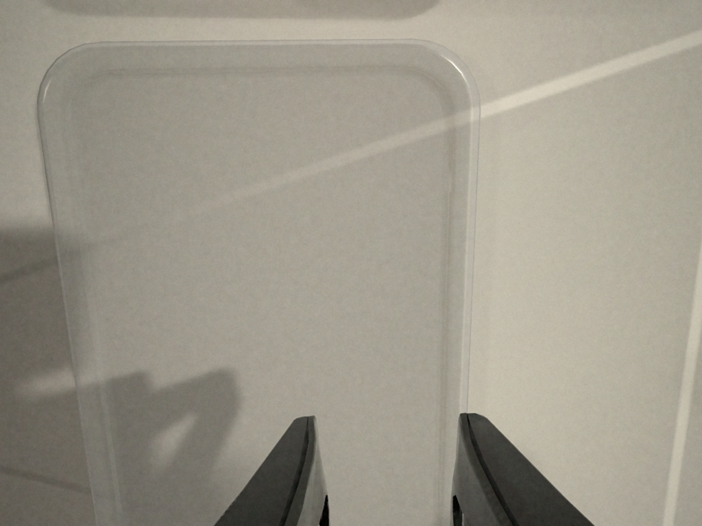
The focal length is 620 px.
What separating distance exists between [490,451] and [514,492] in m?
0.011

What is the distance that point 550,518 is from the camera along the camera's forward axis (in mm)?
66

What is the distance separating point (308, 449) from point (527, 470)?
2.9cm

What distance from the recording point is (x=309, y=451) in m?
0.084

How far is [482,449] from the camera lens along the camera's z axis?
0.084m

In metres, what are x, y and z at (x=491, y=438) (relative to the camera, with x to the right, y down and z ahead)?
(0.020, 0.025, 0.088)

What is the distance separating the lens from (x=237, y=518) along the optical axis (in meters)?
0.067

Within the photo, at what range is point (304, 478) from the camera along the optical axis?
76 mm

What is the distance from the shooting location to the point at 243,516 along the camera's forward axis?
0.068m

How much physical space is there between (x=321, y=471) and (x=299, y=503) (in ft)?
0.065

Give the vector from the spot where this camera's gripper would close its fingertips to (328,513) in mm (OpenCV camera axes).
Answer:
(-9, 7, -7)

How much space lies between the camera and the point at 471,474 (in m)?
0.080

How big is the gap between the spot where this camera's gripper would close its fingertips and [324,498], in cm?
1.5

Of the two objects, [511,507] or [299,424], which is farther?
[299,424]

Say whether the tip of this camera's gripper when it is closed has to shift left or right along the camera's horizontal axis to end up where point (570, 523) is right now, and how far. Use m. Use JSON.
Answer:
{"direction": "right", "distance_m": 0.017}

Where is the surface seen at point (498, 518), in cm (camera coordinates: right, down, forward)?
(1.6, 2.7, 6.6)

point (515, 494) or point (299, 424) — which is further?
point (299, 424)

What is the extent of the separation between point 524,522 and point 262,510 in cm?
2.8

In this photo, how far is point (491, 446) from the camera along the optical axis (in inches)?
3.36

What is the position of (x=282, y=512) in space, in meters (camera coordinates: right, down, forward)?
(-0.008, 0.027, 0.068)

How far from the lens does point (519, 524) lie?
65 mm
